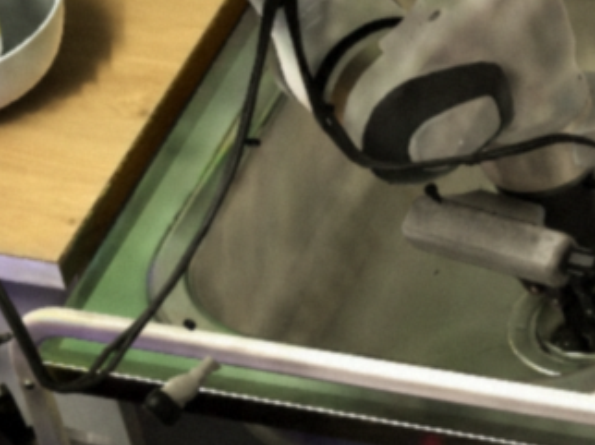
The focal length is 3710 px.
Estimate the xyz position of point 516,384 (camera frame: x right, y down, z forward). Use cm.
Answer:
(14.0, 10.4, 237.7)

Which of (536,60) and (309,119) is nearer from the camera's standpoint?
(536,60)

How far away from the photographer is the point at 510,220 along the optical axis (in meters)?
2.552

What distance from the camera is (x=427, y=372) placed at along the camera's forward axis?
2.400 m

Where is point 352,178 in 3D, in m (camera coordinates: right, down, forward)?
(0.042, -0.034, 2.842)

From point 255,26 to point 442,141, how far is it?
35.0 cm

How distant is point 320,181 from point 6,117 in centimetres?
24.1

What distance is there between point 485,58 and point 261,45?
0.169 meters

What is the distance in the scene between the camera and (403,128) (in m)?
2.474

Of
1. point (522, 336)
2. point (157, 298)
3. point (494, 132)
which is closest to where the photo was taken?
point (157, 298)

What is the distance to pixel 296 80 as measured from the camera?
8.407ft

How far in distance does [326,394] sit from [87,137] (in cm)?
34.5

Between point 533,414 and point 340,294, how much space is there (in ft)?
1.394

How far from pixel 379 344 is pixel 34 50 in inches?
13.14

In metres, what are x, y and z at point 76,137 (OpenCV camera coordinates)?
(-0.163, -0.063, 2.736)

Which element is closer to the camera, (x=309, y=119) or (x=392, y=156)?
(x=392, y=156)

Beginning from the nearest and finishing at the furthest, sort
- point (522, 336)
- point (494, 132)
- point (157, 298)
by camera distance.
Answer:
point (157, 298), point (494, 132), point (522, 336)

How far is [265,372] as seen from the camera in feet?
8.271

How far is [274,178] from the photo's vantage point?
2727 millimetres

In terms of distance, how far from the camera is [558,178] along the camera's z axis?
2.569 metres

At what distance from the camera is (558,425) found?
2431 mm

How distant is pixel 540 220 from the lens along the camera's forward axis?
2564mm

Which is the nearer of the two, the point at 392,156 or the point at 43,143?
the point at 392,156
